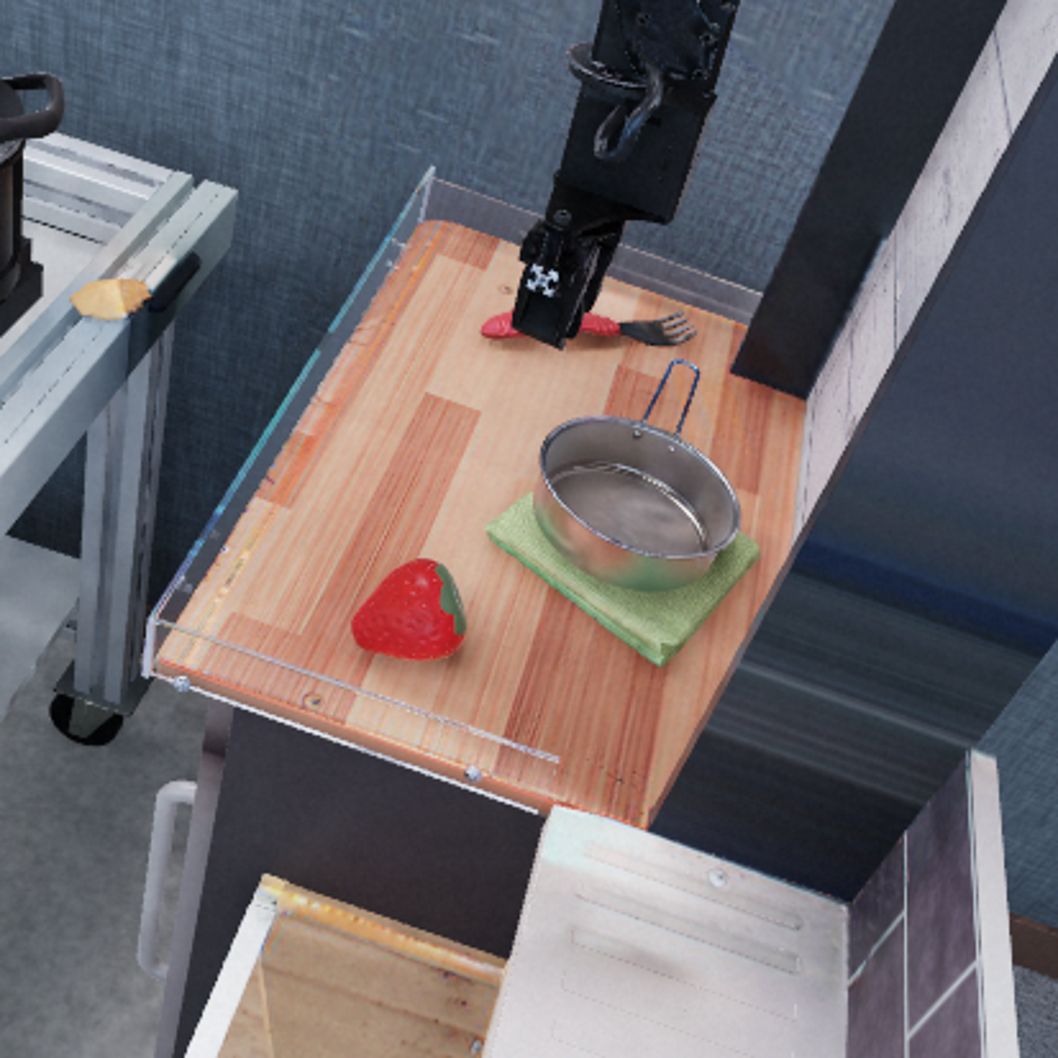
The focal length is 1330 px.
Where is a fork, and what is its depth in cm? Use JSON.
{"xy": [631, 329], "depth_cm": 76.7}
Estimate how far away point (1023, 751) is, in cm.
104.9
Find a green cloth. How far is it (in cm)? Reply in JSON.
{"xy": [651, 639], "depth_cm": 57.0}
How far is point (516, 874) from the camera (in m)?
0.548
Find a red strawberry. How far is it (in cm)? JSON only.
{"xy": [388, 623], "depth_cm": 52.1}
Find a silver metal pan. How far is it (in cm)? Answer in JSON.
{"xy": [634, 480], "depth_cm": 65.7}
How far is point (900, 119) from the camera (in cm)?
64.9
